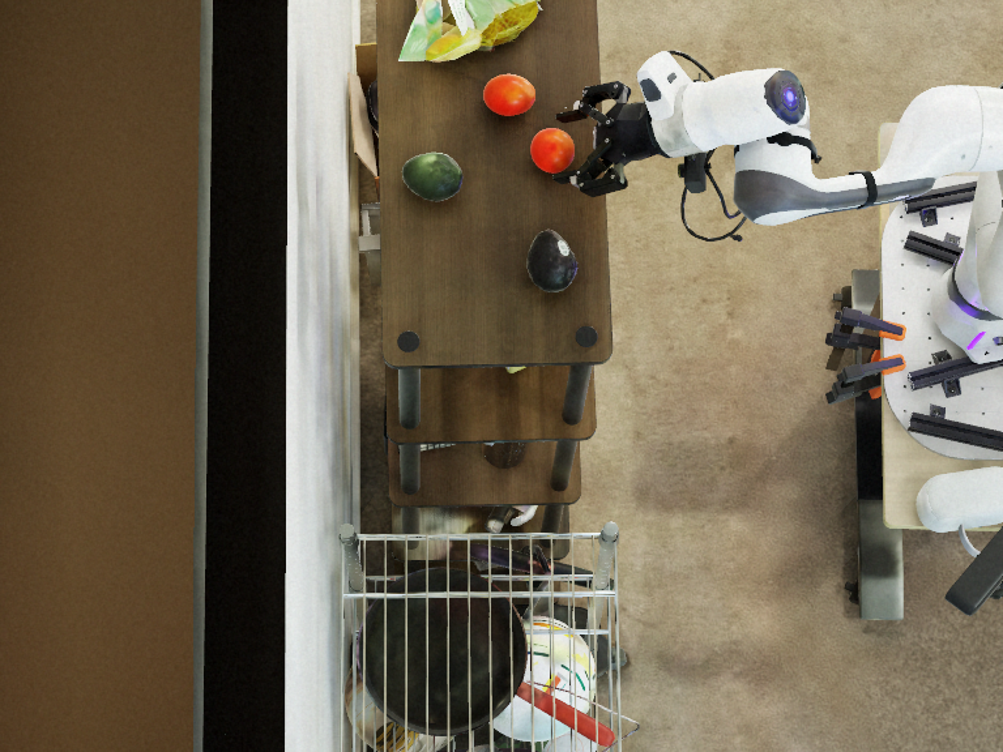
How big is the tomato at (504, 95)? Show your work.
Actual size ≈ 6.8 cm
Edges: (483, 95), (535, 95)
Apparent size = 535 - 483 = 52 px
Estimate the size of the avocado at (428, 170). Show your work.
Actual size ≈ 7.1 cm
Edges: (414, 156), (453, 195)
Apparent size = √((453 - 414)² + (195 - 156)²) = 55 px
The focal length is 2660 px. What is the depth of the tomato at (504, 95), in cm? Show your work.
Distance from the camera = focal length × actual size / apparent size = 2660 × 6.8 / 52 = 347.8 cm
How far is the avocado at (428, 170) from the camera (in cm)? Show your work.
Distance from the camera = focal length × actual size / apparent size = 2660 × 7.1 / 55 = 343.4 cm
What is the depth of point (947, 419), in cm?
409.8
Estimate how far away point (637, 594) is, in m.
4.76
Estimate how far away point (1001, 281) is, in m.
3.76
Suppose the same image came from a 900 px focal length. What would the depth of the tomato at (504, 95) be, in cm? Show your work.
Distance from the camera = focal length × actual size / apparent size = 900 × 6.8 / 52 = 117.7 cm
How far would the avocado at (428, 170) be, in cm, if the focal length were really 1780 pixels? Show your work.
Distance from the camera = focal length × actual size / apparent size = 1780 × 7.1 / 55 = 229.8 cm
